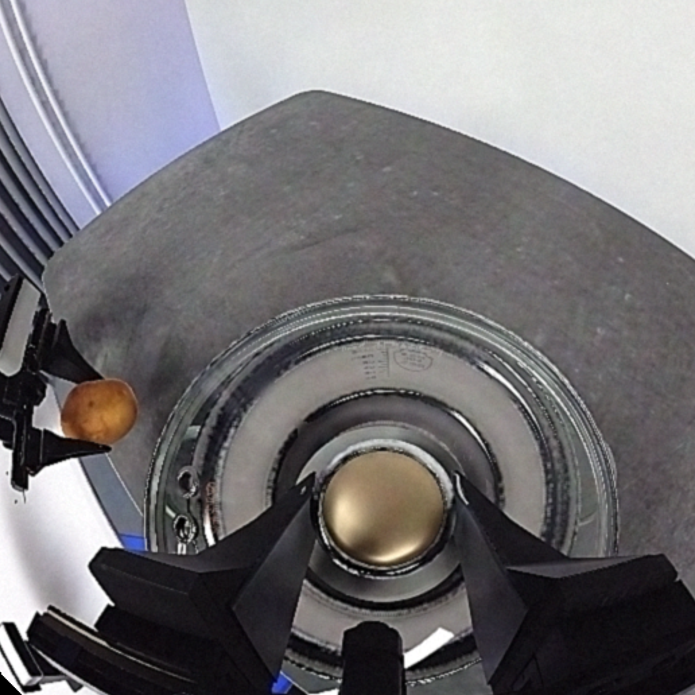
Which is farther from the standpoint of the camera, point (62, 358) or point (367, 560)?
point (62, 358)

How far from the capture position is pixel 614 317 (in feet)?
1.195

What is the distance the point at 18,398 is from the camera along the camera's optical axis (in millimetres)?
198

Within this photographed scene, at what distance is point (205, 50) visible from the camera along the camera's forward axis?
0.936 metres

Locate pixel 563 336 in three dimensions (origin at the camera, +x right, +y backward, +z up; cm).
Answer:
(24.5, -36.3, 1.0)

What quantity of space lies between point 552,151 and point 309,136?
45.7 cm

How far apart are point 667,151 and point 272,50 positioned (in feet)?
3.157

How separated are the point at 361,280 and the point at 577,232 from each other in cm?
32.8

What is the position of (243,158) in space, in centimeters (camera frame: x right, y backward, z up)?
(-20.9, -61.4, 35.4)

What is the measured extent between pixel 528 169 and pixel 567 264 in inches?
8.94

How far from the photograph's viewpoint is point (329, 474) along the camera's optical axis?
0.358 ft

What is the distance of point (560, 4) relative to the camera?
0.907 feet

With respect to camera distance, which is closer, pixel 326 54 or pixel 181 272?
pixel 181 272

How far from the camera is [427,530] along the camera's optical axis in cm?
9.7

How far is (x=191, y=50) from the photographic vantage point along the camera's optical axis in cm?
95.2

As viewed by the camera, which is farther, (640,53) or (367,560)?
(640,53)

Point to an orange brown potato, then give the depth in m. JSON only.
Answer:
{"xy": [82, 420], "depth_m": 0.256}

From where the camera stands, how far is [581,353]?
1.148ft
